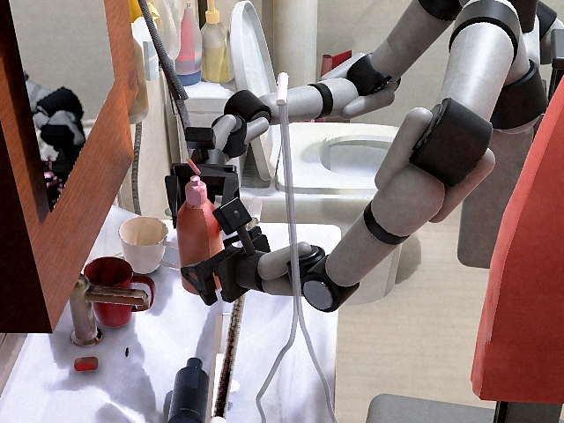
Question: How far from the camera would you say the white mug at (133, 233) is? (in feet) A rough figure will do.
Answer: 5 feet

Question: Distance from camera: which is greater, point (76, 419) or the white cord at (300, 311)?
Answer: point (76, 419)

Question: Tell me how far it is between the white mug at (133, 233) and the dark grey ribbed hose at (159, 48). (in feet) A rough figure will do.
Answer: 1 foot

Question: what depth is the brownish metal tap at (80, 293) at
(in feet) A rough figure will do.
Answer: 5 feet

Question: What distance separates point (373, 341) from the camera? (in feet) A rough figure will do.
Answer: 9 feet

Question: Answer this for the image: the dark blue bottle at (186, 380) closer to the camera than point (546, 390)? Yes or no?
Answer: no

